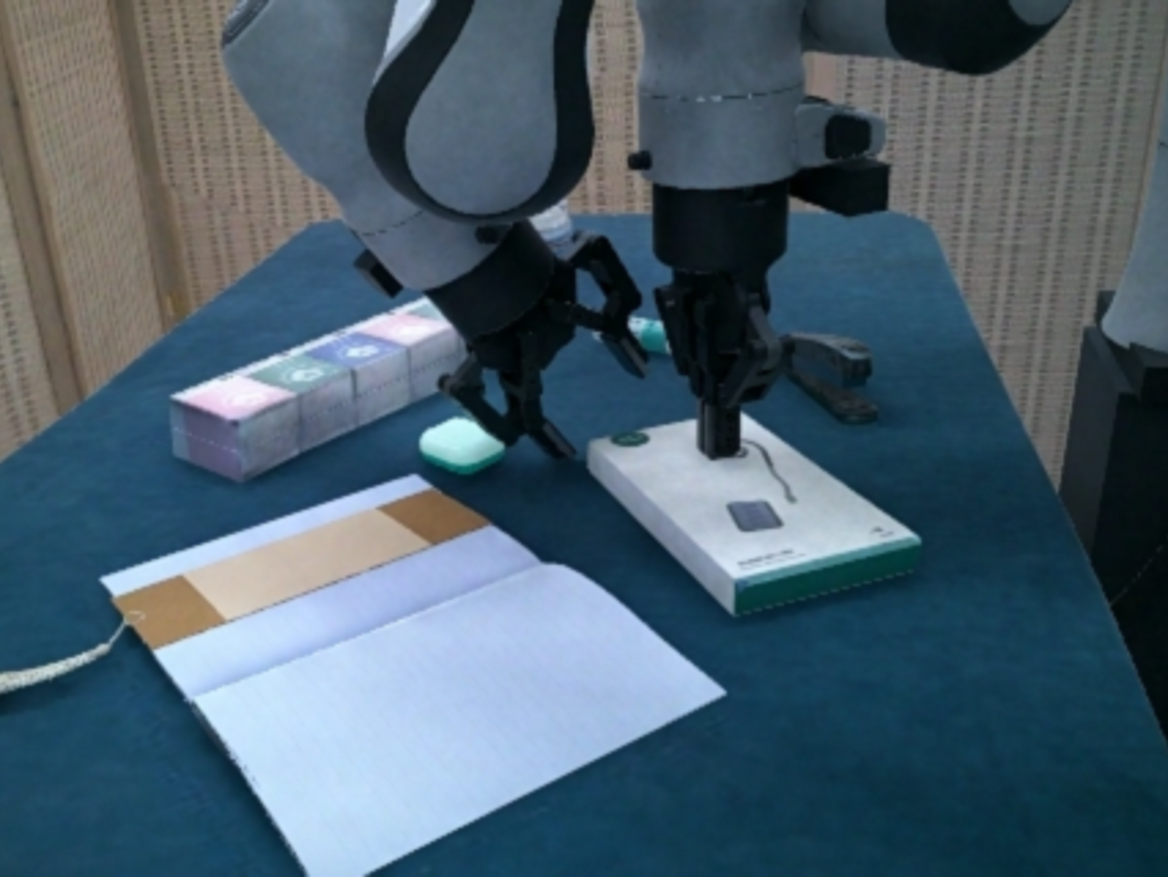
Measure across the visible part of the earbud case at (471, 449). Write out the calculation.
Real size ≈ 5.3 cm
Edges: (424, 431), (497, 460)
Apparent size = √((497 − 424)² + (460 − 431)²) = 79 px
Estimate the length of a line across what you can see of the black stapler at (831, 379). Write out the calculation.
Real size ≈ 5.6 cm
Edges: (829, 413), (835, 334)
Apparent size = √((835 − 829)² + (413 − 334)²) = 79 px
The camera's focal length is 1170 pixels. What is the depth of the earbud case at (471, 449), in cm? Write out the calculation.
Depth = focal length × real size / apparent size = 1170 × 5.3 / 79 = 78.5 cm
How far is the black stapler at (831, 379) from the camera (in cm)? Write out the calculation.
Depth = focal length × real size / apparent size = 1170 × 5.6 / 79 = 82.9 cm
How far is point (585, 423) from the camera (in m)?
0.833
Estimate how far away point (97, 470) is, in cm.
81.6
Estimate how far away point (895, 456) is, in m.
0.754
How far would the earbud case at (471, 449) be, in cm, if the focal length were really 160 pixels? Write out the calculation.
Depth = focal length × real size / apparent size = 160 × 5.3 / 79 = 10.7 cm
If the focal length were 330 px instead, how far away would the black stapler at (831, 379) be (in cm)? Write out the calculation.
Depth = focal length × real size / apparent size = 330 × 5.6 / 79 = 23.4 cm
